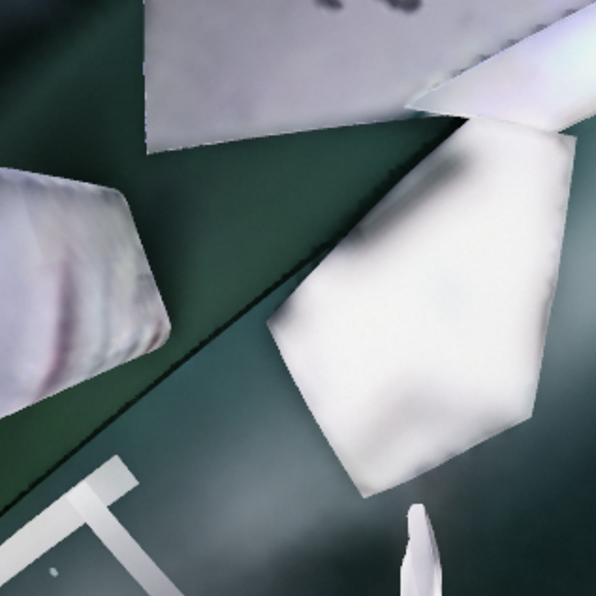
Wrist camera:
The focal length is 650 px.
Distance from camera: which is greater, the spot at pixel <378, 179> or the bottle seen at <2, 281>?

the spot at pixel <378, 179>

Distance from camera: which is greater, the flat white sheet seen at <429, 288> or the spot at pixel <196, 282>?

the spot at pixel <196, 282>

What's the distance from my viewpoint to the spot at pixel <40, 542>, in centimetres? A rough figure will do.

19 cm

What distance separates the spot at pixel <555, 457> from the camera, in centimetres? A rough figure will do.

17 cm

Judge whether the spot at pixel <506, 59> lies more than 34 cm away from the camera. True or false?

false

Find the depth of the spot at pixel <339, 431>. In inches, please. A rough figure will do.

7 in

